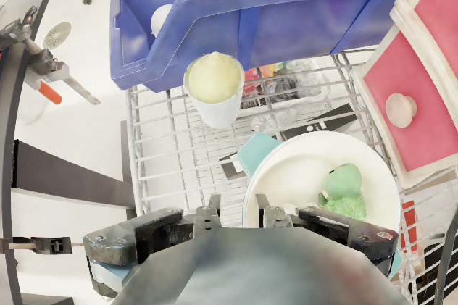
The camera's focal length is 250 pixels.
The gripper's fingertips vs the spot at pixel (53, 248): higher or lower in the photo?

higher

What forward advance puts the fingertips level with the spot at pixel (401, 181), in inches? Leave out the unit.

1.7

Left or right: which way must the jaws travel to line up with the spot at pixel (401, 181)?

right

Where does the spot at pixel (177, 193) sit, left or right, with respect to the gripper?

left

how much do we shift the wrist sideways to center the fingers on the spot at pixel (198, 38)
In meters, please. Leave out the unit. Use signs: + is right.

-0.031

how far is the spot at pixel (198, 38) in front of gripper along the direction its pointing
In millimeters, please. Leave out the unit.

11

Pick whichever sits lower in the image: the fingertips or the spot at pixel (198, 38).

the fingertips

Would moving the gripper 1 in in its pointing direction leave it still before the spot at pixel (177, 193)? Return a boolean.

true

